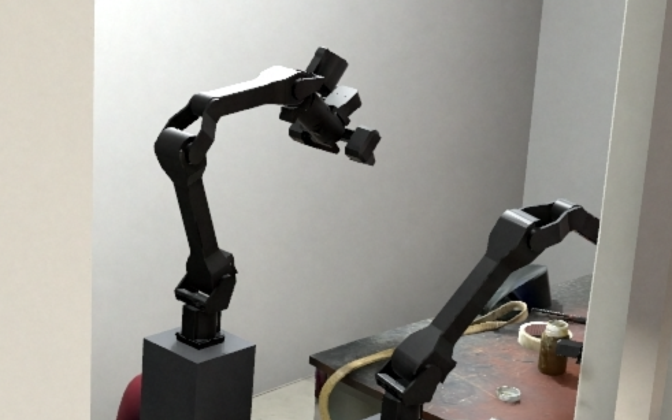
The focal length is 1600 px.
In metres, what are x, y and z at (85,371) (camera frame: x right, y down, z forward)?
(-0.201, 0.129, 1.267)

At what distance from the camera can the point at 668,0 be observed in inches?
78.39

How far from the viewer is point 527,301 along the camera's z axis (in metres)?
3.03

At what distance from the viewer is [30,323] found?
3.979 ft

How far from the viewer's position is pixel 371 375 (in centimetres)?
270.9

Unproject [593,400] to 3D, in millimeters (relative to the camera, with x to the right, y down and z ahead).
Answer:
(350, 260, 2203)

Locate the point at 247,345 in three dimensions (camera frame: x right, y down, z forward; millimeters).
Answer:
(-155, 237, 2783)

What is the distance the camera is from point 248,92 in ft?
8.79

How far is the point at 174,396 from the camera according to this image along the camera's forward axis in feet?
9.01

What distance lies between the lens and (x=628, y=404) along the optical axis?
2.13 meters

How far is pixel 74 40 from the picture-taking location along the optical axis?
3.876 feet

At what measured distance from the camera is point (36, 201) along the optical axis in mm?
1189
